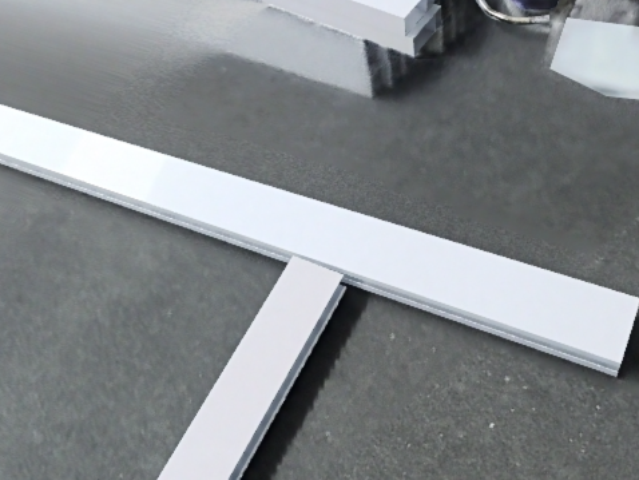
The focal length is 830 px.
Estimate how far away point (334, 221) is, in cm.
107.9
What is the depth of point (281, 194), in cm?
112.4
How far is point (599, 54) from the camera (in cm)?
120.4
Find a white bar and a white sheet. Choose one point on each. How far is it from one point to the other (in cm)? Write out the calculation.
White bar: pixel (302, 297), depth ≈ 102.2 cm
White sheet: pixel (610, 59), depth ≈ 119.4 cm
Difference in the image plane ≈ 55.9 cm
Depth difference = 119.4 - 102.2 = 17.2 cm
Straight-line distance = √(difference in the image plane² + depth difference²) = √(55.9² + 17.2²) = 58.5 cm
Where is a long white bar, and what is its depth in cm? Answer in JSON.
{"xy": [403, 258], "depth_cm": 102.3}
